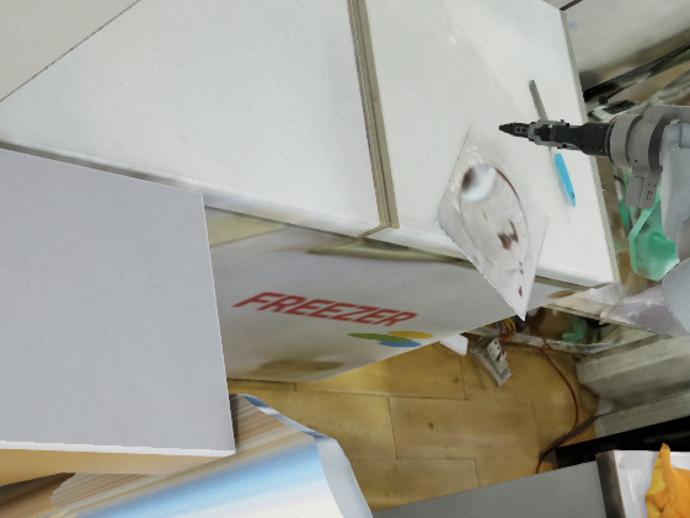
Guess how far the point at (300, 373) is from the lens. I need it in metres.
2.28 m

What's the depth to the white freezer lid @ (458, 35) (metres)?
1.77 m

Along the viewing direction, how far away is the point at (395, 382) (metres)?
2.66 m

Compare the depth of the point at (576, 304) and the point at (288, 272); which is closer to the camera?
the point at (288, 272)

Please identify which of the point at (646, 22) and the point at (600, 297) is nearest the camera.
the point at (646, 22)

